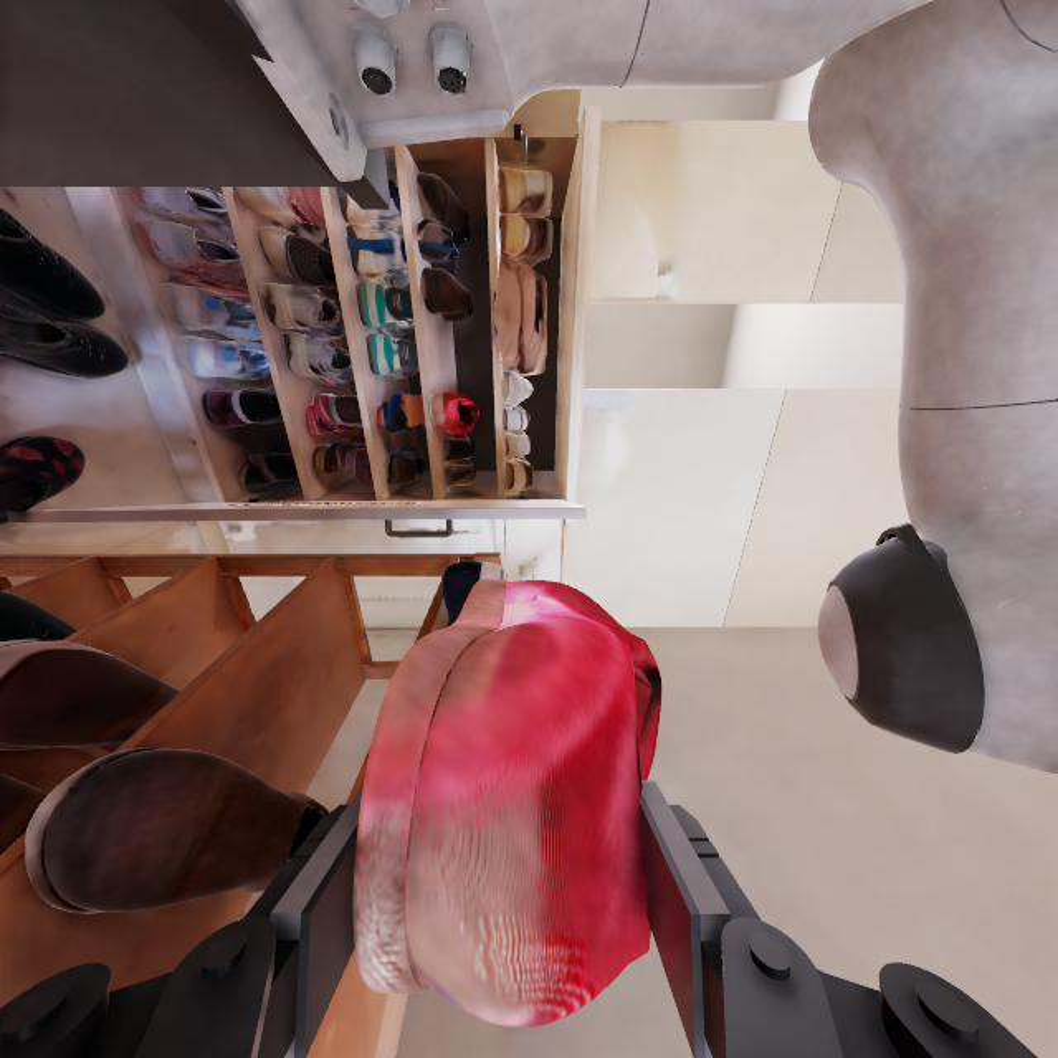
What would you say the width of the red slipper at (533, 810) is? ~6.2 cm
Depth-wise, the black shoe at (23, 278) or the red slipper at (533, 810): which comes first? The red slipper
I'd like the distance from the camera to the brown slipper at (154, 845). ~21.9 cm
